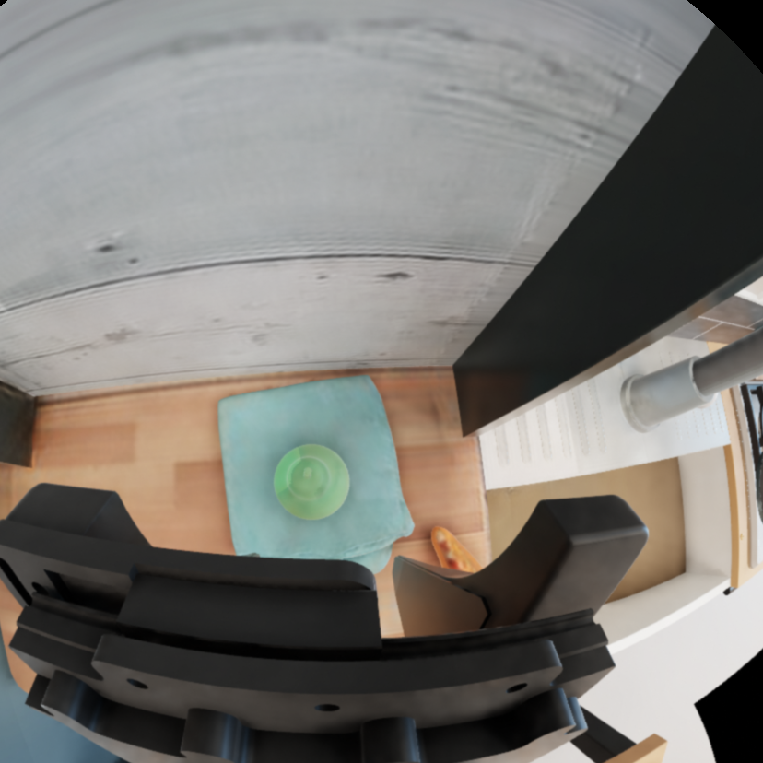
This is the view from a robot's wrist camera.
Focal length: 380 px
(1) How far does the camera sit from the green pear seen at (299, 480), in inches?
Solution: Roughly 6.7 inches.
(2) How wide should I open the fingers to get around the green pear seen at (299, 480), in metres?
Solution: Roughly 0.040 metres.
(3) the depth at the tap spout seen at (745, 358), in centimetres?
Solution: Roughly 13.1 centimetres.
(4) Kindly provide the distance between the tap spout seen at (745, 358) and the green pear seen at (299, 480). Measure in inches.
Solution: Roughly 10.7 inches.
